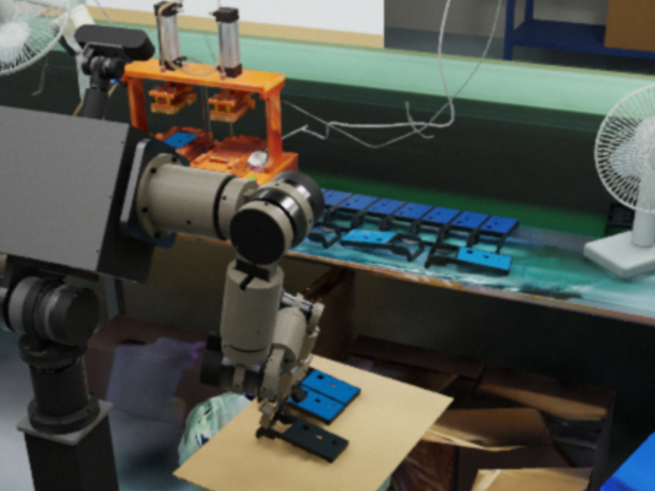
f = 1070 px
- Distance of the spot at pixel (x=32, y=138) from the lens? Answer in a sentence.
- The image puts the spot at pixel (x=32, y=138) at a depth of 1.96 meters.
- Camera distance of the spot at pixel (x=129, y=438)? Answer in a sentence.
- The range from the camera to the spot at pixel (x=129, y=438) is 3.19 meters.
- Can you tell how far the spot at pixel (x=173, y=275) is from the camera? Answer in a sentence.
- Relative to the camera, the spot at pixel (x=173, y=275) sits at a depth of 4.12 meters.
- Does the spot at pixel (x=357, y=70) or the white fan near (x=649, y=257) sit farther from the camera? Answer in a sentence.
- Checking the spot at pixel (x=357, y=70) against the white fan near (x=649, y=257), the farther from the camera turns out to be the spot at pixel (x=357, y=70).
- Is the spot at pixel (x=549, y=361) set back farther from the camera than the tan flat rectangular sheet near (x=370, y=430)?
- Yep
- Answer this for the image: the spot at pixel (x=238, y=83) closer to the camera than the spot at pixel (x=386, y=330)?
- Yep
